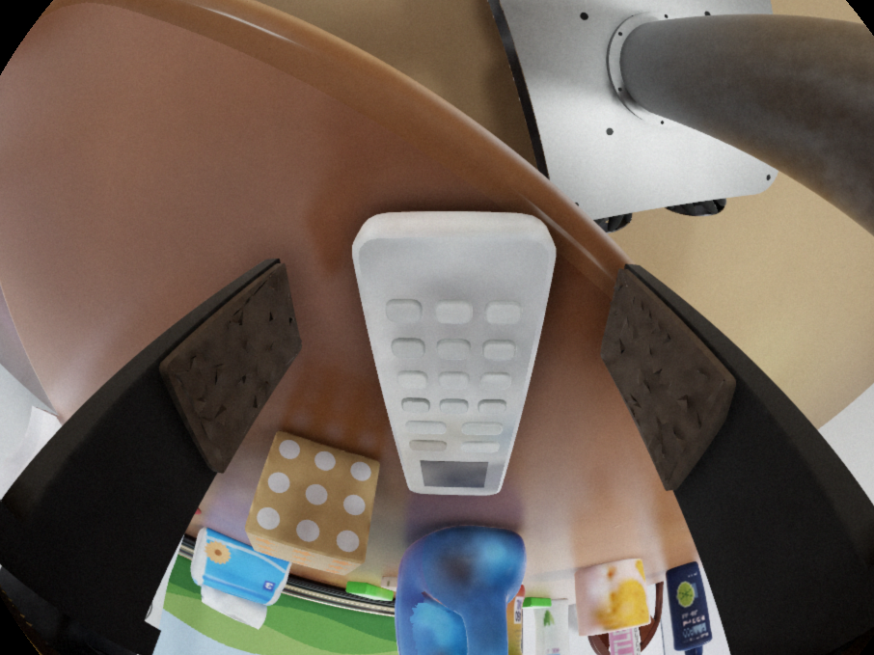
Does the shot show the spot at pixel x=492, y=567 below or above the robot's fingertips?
below

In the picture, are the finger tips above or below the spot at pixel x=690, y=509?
above

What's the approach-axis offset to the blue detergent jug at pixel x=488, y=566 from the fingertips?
25 millimetres

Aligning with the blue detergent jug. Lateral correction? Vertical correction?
26 millimetres right, 204 millimetres down

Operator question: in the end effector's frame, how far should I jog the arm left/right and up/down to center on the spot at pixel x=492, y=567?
28 millimetres right, 205 millimetres down

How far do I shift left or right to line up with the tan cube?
62 millimetres left

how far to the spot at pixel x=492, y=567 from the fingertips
209 millimetres

